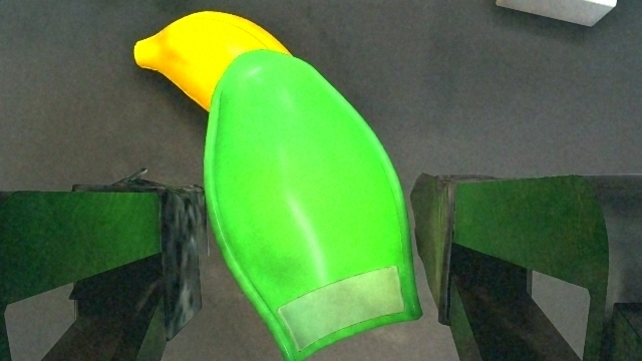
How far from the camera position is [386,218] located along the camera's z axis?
130 mm

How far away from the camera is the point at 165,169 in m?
0.25

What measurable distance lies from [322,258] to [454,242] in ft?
0.10

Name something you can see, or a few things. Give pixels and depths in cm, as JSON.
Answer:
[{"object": "green husk leaf", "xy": [321, 167], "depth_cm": 13.7}]

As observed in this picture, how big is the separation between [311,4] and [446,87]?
0.06m

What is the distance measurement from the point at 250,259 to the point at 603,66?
184 millimetres

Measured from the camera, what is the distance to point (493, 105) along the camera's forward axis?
0.847 feet

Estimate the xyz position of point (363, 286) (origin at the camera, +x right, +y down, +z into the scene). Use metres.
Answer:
(0.008, 0.019, 0.130)

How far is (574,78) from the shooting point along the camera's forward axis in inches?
10.24

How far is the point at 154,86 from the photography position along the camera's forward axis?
25.6 centimetres

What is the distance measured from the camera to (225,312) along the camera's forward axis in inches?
9.73

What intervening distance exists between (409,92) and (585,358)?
0.660 feet

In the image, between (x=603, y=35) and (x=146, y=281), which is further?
(x=603, y=35)

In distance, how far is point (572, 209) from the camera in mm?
64

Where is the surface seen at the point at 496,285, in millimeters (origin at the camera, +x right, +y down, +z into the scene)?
(26, 16, 110)

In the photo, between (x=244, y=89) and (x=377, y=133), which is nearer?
(x=244, y=89)

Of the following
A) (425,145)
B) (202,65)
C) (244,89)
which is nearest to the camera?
(244,89)

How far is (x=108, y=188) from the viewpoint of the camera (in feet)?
0.34
